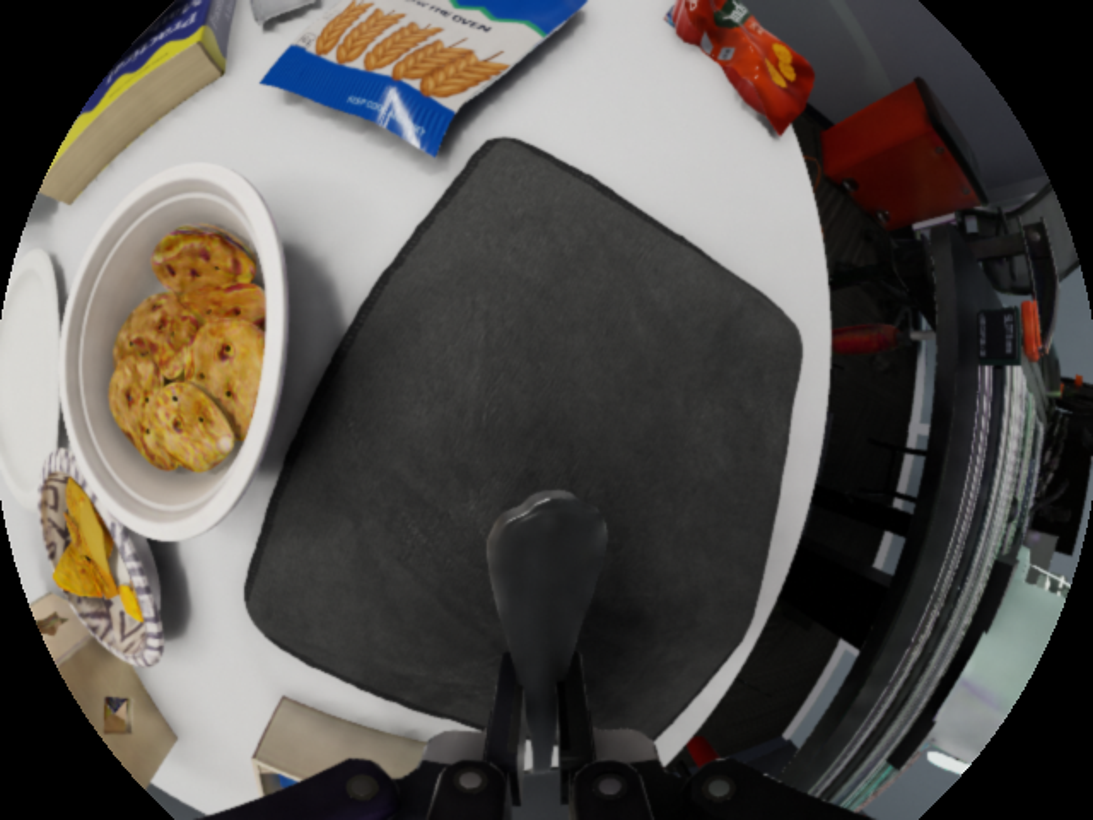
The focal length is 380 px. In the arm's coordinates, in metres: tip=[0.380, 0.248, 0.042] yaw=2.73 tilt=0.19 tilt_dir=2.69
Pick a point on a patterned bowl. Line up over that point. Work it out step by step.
Patterned bowl: pixel (142, 552)
Where the gripper would land: (507, 545)
Error right in the picture: about -0.225 m
Error up in the picture: about -0.012 m
Picture right, in the arm's axes = (cos(yaw), sin(yaw)) = (cos(2.73), sin(2.73)) = (-0.916, 0.400)
Picture up, in the arm's axes = (-sin(yaw), cos(yaw)) = (-0.400, -0.916)
Move = error right * picture right + error up * picture up = -0.225 * (-0.916, 0.400) + (-0.012) * (-0.400, -0.916) = (0.211, -0.079) m
Goal = tip + move = (0.380, 0.248) + (0.211, -0.079) = (0.591, 0.169) m
Length of the move = sqrt(0.211^2 + (-0.079)^2) = 0.225 m
Lined up before the move (within 0.02 m)? 0.225 >= 0.02, so no
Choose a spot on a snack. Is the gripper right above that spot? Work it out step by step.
Snack: pixel (209, 436)
Where the gripper would land: (507, 545)
Error right in the picture: about -0.132 m
Error up in the picture: about 0.060 m
Picture right, in the arm's axes = (cos(yaw), sin(yaw)) = (cos(2.73), sin(2.73)) = (-0.916, 0.400)
Picture up, in the arm's axes = (-sin(yaw), cos(yaw)) = (-0.400, -0.916)
Move = error right * picture right + error up * picture up = -0.132 * (-0.916, 0.400) + 0.060 * (-0.400, -0.916) = (0.097, -0.108) m
Goal = tip + move = (0.380, 0.248) + (0.097, -0.108) = (0.477, 0.140) m
Length of the move = sqrt(0.097^2 + (-0.108)^2) = 0.145 m
Lined up (within 0.02 m)? 0.145 >= 0.02, so no
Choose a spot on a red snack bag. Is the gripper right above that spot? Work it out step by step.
Red snack bag: pixel (753, 76)
Where the gripper would land: (507, 545)
Error right in the picture: about 0.161 m
Error up in the picture: about 0.296 m
Picture right, in the arm's axes = (cos(yaw), sin(yaw)) = (cos(2.73), sin(2.73)) = (-0.916, 0.400)
Picture up, in the arm's axes = (-sin(yaw), cos(yaw)) = (-0.400, -0.916)
Move = error right * picture right + error up * picture up = 0.161 * (-0.916, 0.400) + 0.296 * (-0.400, -0.916) = (-0.266, -0.207) m
Goal = tip + move = (0.380, 0.248) + (-0.266, -0.207) = (0.114, 0.041) m
Length of the move = sqrt((-0.266)^2 + (-0.207)^2) = 0.337 m
Lined up (within 0.02 m)? 0.337 >= 0.02, so no
